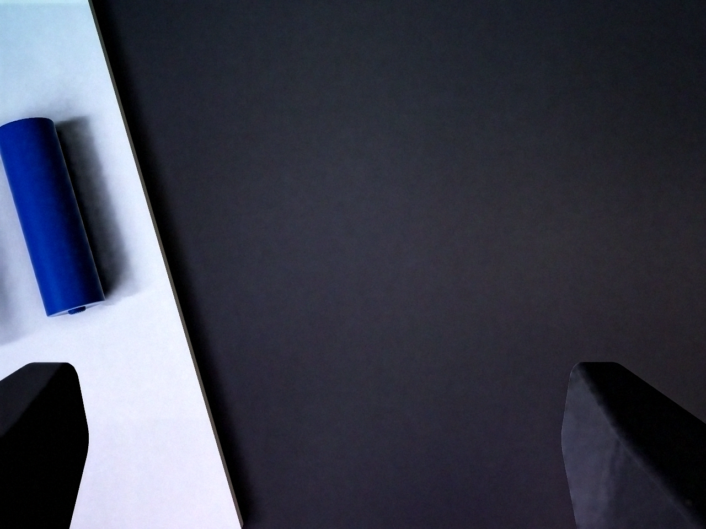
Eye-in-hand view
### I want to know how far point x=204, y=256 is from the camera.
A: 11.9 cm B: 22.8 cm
B: 22.8 cm

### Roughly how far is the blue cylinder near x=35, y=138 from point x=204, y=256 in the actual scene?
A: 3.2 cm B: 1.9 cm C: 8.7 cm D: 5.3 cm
D: 5.3 cm

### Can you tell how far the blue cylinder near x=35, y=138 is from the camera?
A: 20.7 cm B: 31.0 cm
A: 20.7 cm

